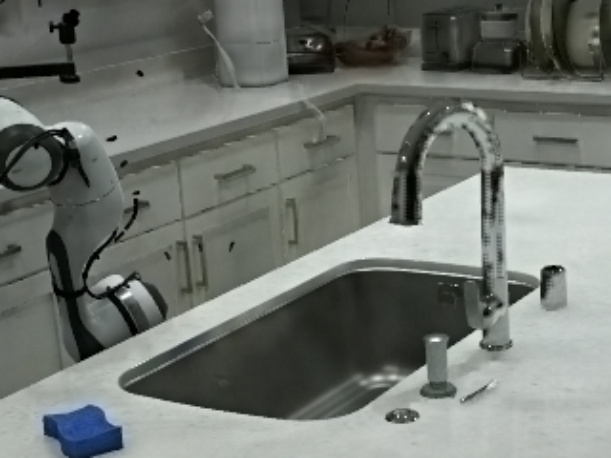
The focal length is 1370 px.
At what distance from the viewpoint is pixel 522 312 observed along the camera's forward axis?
2.23 meters

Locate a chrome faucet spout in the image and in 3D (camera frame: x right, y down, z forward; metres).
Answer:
(403, 172), at (0.132, -0.075, 1.849)

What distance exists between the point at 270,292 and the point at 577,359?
641 mm

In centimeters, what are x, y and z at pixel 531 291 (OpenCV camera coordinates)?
(40.1, 10.9, 241.8)

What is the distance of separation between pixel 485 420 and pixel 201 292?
2.39 metres

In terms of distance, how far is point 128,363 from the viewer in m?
2.12

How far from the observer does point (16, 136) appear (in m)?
2.10

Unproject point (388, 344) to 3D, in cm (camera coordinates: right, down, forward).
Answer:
(15.8, 22.1, 262.7)

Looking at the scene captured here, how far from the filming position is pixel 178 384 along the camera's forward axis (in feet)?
7.19

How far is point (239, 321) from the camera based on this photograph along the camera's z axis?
2.33 meters

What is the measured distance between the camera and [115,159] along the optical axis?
12.299 ft

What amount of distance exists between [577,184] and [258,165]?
1450mm

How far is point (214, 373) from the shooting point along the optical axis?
2267mm

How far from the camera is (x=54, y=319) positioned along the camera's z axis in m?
3.63
